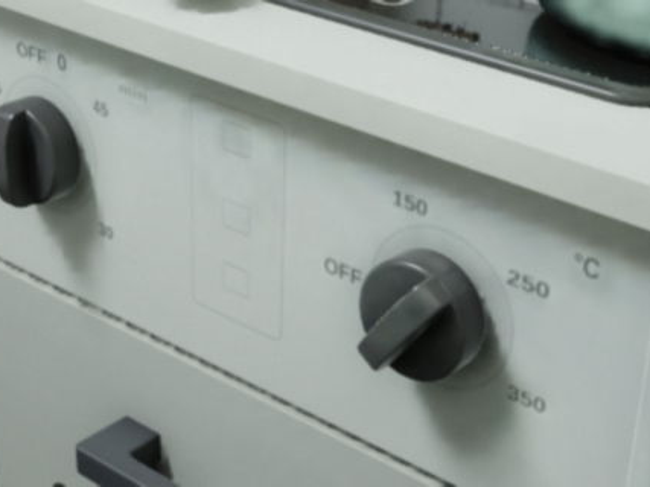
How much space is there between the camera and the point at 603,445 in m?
0.397

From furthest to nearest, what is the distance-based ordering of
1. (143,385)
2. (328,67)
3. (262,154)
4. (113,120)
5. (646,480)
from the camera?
(143,385)
(113,120)
(262,154)
(328,67)
(646,480)

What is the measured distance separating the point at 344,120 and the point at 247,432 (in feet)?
0.471

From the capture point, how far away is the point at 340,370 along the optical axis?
18.05 inches

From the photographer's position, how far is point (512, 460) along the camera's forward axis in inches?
16.61

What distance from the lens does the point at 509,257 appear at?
15.62 inches

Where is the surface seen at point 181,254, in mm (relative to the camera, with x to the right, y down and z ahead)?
(-50, 4, 492)

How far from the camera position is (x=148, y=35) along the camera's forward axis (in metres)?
0.448

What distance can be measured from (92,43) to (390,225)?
0.135m

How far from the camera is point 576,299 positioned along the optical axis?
0.386m

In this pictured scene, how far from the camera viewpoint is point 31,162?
1.671 ft

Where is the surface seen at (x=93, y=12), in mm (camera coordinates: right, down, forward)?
(-76, -76, 462)

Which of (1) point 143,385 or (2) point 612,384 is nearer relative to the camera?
(2) point 612,384

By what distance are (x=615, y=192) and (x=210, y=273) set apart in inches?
6.92

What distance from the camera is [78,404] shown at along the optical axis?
0.564 meters

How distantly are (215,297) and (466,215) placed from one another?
0.120 metres

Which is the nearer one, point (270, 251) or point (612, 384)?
point (612, 384)

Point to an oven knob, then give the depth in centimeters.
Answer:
(408, 318), 39.9 centimeters
